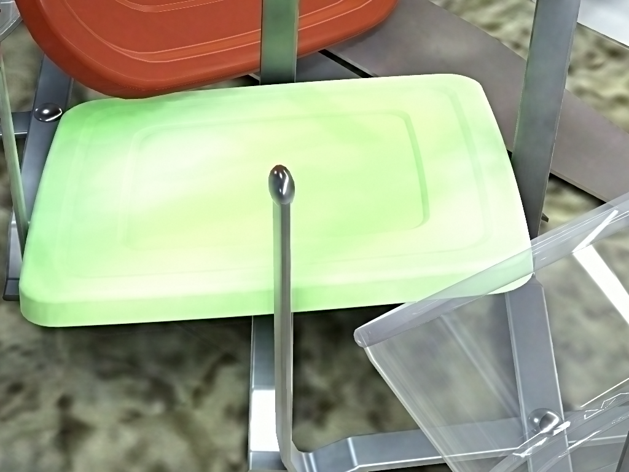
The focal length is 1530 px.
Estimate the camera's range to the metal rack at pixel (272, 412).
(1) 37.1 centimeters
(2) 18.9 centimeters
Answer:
(1)
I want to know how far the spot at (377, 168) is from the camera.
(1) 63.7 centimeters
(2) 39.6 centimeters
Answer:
(2)
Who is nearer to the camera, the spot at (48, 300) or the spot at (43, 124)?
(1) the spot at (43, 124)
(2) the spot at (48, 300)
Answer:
(2)
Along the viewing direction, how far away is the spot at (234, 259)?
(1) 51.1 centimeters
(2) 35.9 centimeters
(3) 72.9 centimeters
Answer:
(2)
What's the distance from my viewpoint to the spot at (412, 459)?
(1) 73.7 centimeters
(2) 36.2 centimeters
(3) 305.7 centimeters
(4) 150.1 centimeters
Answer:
(2)
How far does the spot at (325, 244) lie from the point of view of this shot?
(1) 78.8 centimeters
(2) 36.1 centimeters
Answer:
(2)
